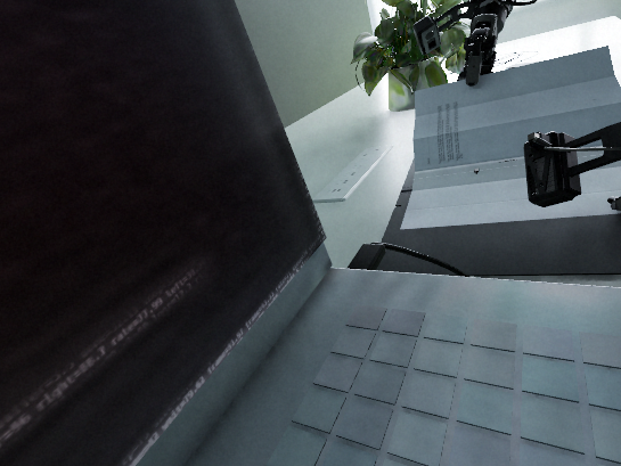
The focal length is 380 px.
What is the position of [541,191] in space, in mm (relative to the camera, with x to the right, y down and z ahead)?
(221, -39, 369)

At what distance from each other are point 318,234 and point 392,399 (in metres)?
0.11

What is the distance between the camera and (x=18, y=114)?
0.10m

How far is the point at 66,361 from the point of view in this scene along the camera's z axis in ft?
0.35

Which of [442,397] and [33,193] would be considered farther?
[442,397]

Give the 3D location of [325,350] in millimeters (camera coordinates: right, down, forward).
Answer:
(6, 54, 174)

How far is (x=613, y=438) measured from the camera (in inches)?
4.53

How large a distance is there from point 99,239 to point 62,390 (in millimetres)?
45

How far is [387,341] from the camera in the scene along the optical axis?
0.17 metres

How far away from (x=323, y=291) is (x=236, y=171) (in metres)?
0.09

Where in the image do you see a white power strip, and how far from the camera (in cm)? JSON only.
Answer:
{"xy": [344, 191], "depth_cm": 71.5}

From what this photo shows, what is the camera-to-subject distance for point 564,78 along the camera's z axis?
62.1cm

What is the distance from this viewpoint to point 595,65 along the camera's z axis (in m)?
0.61

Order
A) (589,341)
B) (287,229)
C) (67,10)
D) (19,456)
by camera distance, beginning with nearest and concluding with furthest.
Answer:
(19,456), (67,10), (589,341), (287,229)

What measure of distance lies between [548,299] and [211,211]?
153 millimetres

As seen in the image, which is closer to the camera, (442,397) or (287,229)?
(442,397)

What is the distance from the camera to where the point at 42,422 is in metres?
0.10

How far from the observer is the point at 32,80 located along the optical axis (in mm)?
107
